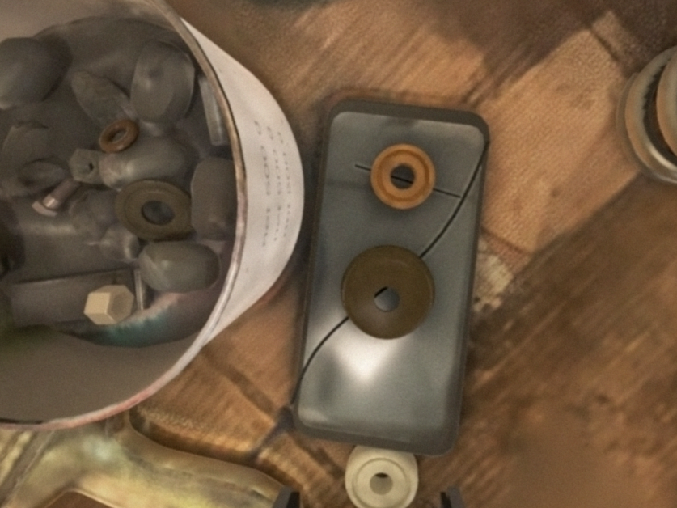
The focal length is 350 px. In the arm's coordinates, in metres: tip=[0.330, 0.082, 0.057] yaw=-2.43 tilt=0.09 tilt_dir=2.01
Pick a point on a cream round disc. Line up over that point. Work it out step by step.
Cream round disc: pixel (405, 469)
Spot straight below the gripper: (376, 427)
Offset right in the image ≈ 0.014 m
Offset up in the image ≈ -0.022 m
Image right, in the arm's axes = (cos(yaw), sin(yaw)) = (cos(-2.43), sin(-2.43)) = (-0.757, -0.653)
Image up, in the arm's axes = (-sin(yaw), cos(yaw)) = (0.653, -0.757)
Move = offset right * image right + offset up * image up = 0.014 * (-0.757, -0.653) + (-0.022) * (0.653, -0.757) = (-0.025, 0.008) m
Target = tip + move = (0.330, 0.082) + (-0.025, 0.008) = (0.305, 0.090) m
Length of the move = sqrt((-0.025)^2 + 0.008^2) = 0.026 m
Lined up before moving (within 0.02 m)? 0.026 >= 0.02, so no
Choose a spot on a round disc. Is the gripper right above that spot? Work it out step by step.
Round disc: pixel (419, 287)
Spot straight below the gripper: (376, 427)
Offset right in the image ≈ 0.019 m
Offset up in the image ≈ 0.073 m
Image right, in the arm's axes = (cos(yaw), sin(yaw)) = (cos(-2.43), sin(-2.43)) = (-0.757, -0.653)
Image up, in the arm's axes = (-sin(yaw), cos(yaw)) = (0.653, -0.757)
Move = offset right * image right + offset up * image up = 0.019 * (-0.757, -0.653) + 0.073 * (0.653, -0.757) = (0.033, -0.068) m
Target = tip + move = (0.330, 0.082) + (0.033, -0.068) = (0.363, 0.014) m
Length of the move = sqrt(0.033^2 + (-0.068)^2) = 0.076 m
Lined up (within 0.02 m)? 0.076 >= 0.02, so no
